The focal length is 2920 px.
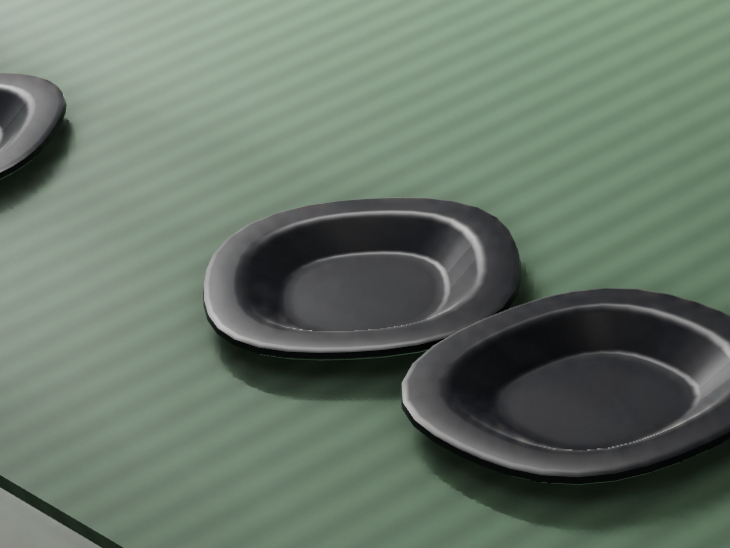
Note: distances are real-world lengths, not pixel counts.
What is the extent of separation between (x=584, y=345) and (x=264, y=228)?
0.268 feet

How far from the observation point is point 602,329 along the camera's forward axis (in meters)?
0.54

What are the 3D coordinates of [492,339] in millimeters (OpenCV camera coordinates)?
(23, 12, 537)

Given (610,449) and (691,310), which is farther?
(691,310)

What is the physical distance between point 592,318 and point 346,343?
4.6 centimetres

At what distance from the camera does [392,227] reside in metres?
0.59

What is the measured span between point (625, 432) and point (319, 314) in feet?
0.26

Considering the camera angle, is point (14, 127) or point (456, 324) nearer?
point (456, 324)

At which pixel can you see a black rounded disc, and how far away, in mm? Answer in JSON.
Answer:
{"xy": [574, 413], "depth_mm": 521}

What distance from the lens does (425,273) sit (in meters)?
0.57

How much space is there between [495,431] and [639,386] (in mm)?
32

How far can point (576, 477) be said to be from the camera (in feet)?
1.62

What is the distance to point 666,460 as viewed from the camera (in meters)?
0.49

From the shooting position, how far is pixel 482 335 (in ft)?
1.76

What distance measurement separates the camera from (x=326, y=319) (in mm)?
563

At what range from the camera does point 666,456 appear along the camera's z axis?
0.50 meters

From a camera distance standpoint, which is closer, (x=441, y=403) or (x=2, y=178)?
(x=441, y=403)

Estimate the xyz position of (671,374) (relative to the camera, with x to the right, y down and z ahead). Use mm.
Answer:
(56, 18, 528)
